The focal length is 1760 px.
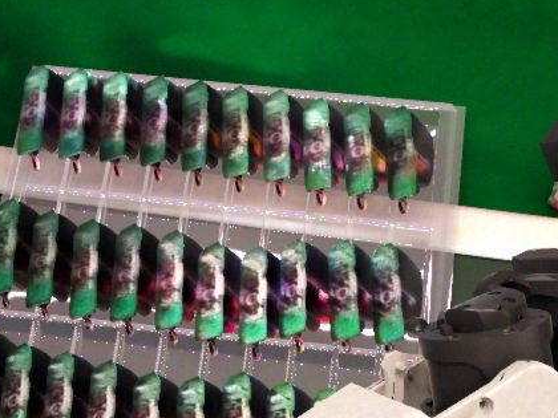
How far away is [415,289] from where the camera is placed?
4.001ft

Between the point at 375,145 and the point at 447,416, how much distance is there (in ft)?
1.711

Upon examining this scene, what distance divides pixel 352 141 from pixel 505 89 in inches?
6.01

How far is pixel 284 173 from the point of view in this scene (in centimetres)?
122.8

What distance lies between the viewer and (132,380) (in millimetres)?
1175

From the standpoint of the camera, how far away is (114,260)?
3.957 feet

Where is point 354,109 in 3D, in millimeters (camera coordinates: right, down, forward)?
(54, -72, 1264)

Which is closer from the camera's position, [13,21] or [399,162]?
[399,162]

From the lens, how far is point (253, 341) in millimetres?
1163

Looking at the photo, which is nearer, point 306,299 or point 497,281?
point 497,281

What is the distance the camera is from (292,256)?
120.2 cm

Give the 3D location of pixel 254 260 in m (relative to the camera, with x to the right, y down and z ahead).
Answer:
(-0.017, 0.035, 1.201)

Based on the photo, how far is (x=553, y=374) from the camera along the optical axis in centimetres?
77.1

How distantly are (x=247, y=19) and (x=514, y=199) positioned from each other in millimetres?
255

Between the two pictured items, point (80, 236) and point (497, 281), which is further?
point (80, 236)

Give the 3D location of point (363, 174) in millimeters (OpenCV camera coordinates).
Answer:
(59, -24, 1230)

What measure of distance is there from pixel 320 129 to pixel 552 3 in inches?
9.70

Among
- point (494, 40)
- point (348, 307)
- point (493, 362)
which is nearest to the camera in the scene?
point (493, 362)

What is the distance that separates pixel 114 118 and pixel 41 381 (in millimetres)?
202

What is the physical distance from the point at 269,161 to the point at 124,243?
119 millimetres

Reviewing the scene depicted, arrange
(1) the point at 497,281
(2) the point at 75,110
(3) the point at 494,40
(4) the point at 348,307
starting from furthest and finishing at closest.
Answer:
1. (3) the point at 494,40
2. (2) the point at 75,110
3. (4) the point at 348,307
4. (1) the point at 497,281

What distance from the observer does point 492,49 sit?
135.4 centimetres

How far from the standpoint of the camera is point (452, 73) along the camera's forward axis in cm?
134.2
